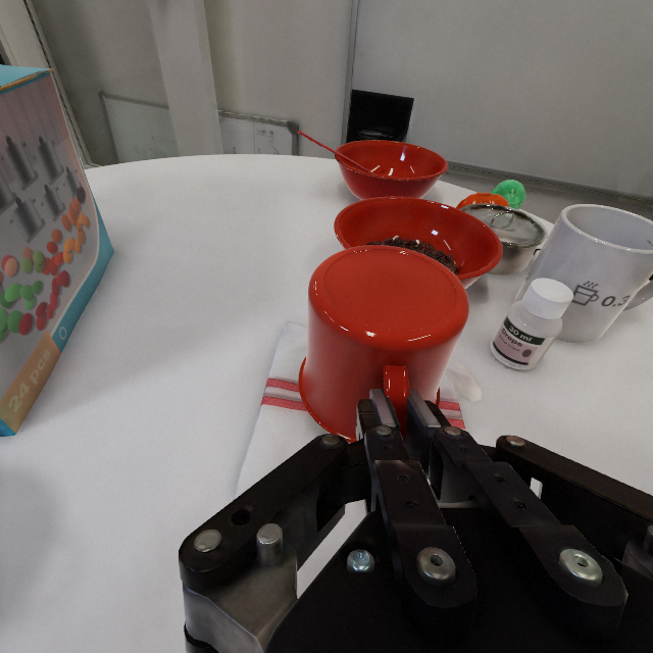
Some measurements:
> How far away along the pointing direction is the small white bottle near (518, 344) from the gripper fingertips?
113 mm
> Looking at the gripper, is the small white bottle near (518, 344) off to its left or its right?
right
